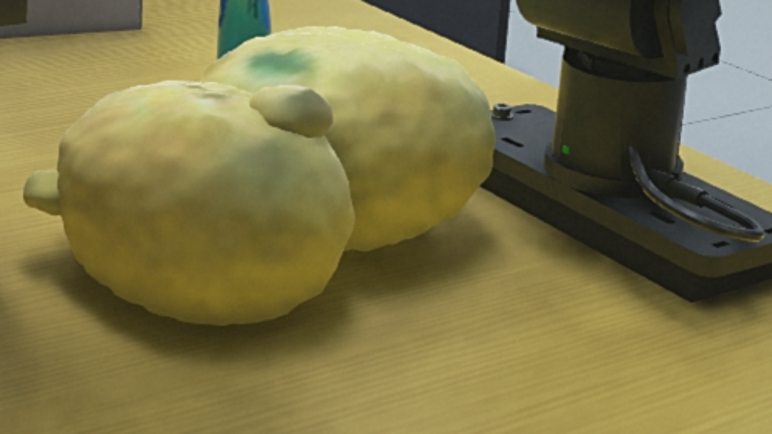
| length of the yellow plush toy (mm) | 204 |
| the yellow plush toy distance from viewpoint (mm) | 652 |
